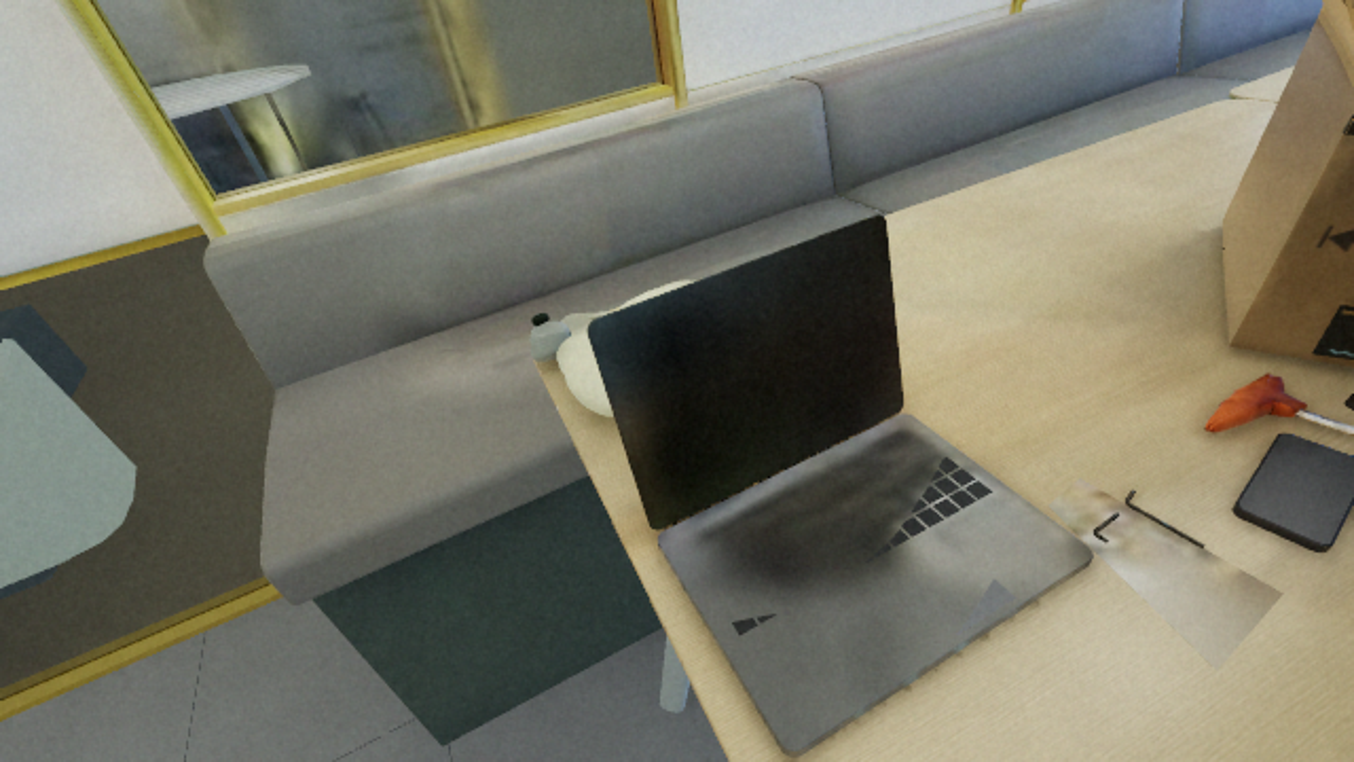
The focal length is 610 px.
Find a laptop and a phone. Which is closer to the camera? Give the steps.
Laptop: pixel (802, 335), depth ≈ 54.5 cm
Phone: pixel (1297, 509), depth ≈ 48.0 cm
Comparison: 48.0 < 54.5
Closer: phone
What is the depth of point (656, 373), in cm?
49.7
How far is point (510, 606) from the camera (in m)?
1.31
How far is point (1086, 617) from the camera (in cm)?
44.6
